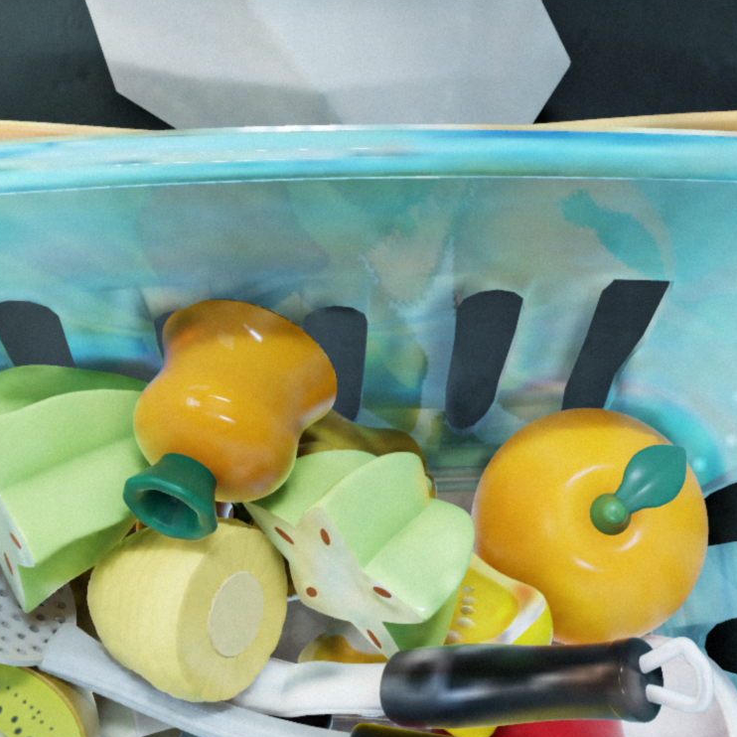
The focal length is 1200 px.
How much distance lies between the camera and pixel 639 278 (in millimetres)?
247

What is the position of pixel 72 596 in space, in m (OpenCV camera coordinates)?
(-0.067, 0.052, 0.279)

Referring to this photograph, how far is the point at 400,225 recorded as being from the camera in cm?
22.4

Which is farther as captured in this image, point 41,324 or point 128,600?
point 41,324

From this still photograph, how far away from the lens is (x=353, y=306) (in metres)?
0.256

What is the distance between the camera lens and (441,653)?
9.52 inches

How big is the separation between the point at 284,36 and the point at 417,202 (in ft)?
0.198

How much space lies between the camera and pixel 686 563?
0.899 ft

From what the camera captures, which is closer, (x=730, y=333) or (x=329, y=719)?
(x=730, y=333)

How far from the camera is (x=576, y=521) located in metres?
0.269

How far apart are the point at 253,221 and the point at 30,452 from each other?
0.068m

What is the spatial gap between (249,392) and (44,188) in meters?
0.058

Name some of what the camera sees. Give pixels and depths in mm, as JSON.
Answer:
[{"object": "yellow toy food", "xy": [181, 587], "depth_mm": 243}, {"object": "orange toy food", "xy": [216, 399], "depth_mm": 234}, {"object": "toy kitchen utensil", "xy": [613, 691], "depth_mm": 211}]

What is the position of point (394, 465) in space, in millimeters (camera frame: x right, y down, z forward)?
(5, 20, 247)

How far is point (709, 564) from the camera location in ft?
0.994

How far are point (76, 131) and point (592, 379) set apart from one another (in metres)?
0.175

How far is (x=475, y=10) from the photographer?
29.4 centimetres

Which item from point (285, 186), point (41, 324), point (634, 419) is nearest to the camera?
point (285, 186)
